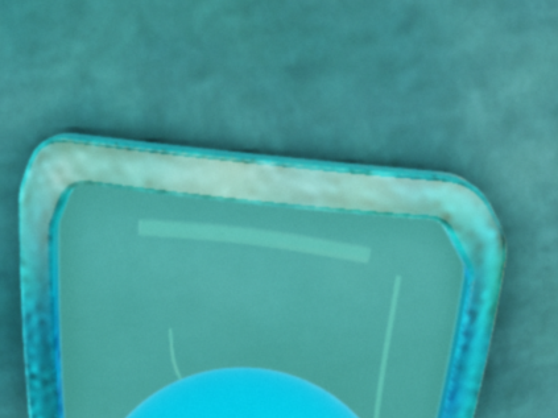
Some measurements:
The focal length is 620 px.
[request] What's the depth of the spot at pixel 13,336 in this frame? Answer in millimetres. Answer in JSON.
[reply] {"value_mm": 152}
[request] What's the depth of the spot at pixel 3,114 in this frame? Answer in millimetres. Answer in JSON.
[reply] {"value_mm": 137}
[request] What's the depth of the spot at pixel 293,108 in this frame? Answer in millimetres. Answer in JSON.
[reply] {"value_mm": 138}
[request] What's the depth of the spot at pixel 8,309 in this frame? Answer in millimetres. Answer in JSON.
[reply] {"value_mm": 150}
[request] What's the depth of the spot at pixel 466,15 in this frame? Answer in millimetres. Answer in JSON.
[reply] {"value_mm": 134}
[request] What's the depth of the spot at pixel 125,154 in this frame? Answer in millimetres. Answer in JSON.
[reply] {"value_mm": 133}
